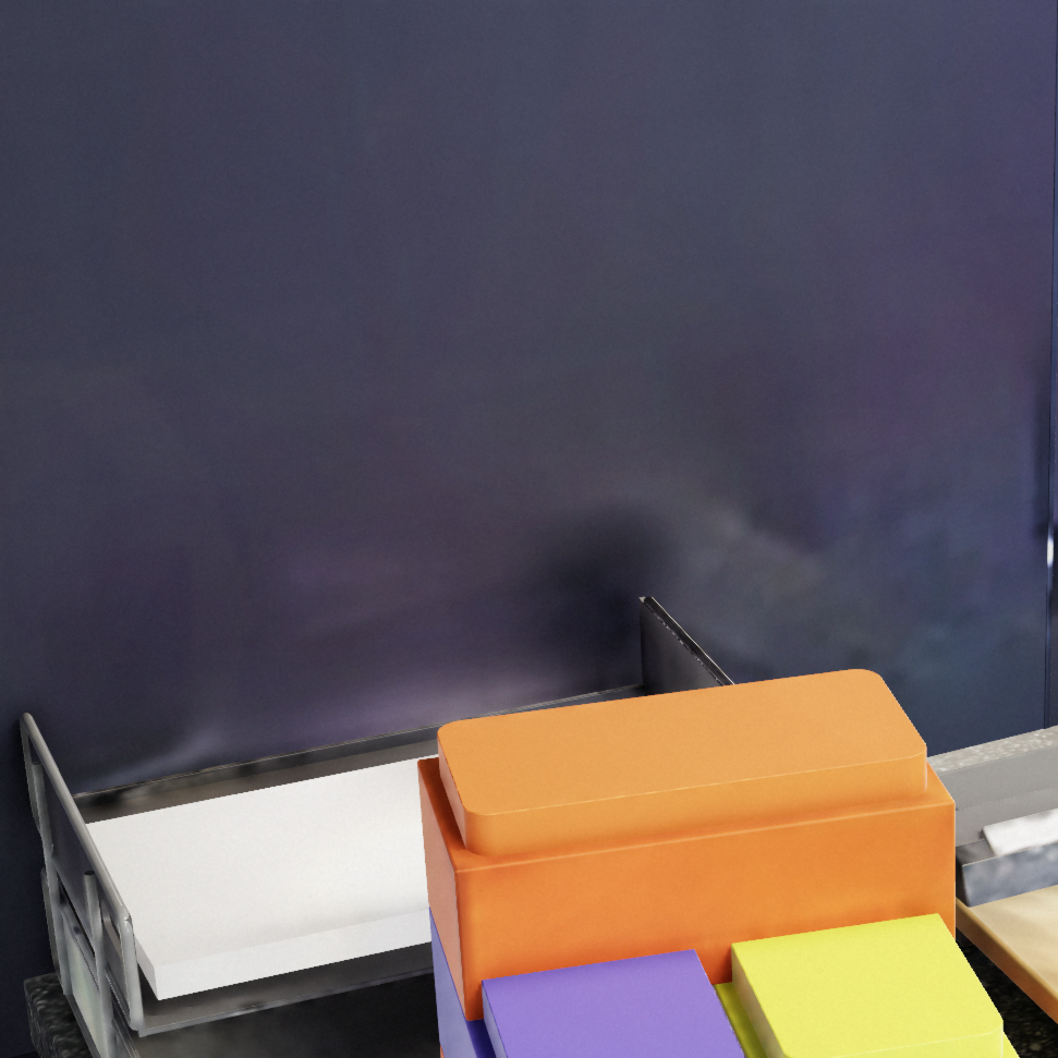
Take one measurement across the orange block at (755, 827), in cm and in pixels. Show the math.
Actual size ≈ 20.5 cm
Opposite edges: (426, 876), (952, 798)
Apparent size = √((952 − 426)² + (876 − 798)²) = 532 px
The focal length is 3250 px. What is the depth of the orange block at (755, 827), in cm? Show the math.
Depth = focal length × actual size / apparent size = 3250 × 20.5 / 532 = 125.2 cm
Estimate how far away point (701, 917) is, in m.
1.246
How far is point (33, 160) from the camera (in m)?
1.389
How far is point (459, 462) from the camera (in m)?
1.533
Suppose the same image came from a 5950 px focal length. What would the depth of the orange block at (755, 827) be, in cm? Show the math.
Depth = focal length × actual size / apparent size = 5950 × 20.5 / 532 = 229.3 cm
